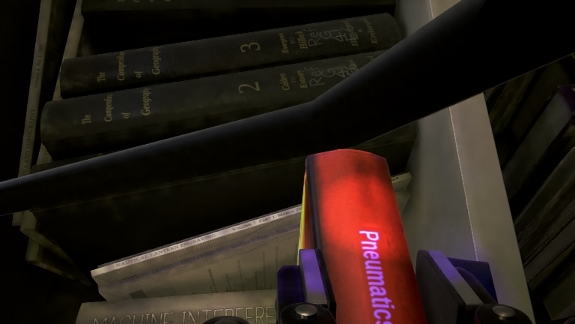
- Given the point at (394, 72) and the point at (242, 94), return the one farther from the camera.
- The point at (242, 94).
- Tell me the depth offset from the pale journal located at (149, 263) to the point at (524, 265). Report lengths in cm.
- 18.3 centimeters.
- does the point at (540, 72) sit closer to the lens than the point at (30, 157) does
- No.
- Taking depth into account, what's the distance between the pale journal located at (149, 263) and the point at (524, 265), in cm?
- 39.6 centimeters.
